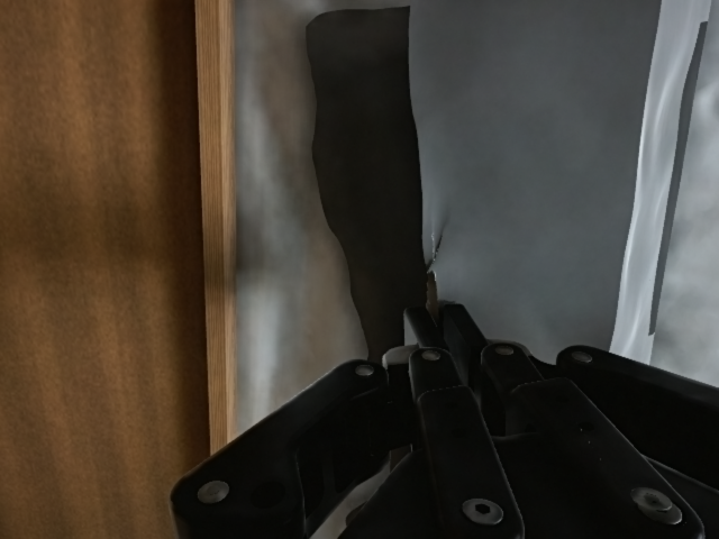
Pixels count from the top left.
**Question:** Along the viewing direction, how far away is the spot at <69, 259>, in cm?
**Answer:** roughly 20.1 centimeters

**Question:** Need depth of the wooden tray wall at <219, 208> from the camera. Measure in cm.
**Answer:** roughly 18.0 centimeters

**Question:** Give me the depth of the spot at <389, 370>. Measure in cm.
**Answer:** roughly 12.8 centimeters

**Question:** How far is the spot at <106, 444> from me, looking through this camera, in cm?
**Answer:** roughly 23.7 centimeters

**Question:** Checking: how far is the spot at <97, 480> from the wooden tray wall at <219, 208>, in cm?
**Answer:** roughly 17.3 centimeters

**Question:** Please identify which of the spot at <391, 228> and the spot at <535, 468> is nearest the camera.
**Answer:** the spot at <535, 468>

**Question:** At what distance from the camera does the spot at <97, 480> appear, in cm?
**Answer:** roughly 24.5 centimeters

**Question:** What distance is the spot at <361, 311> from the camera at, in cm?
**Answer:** roughly 21.7 centimeters

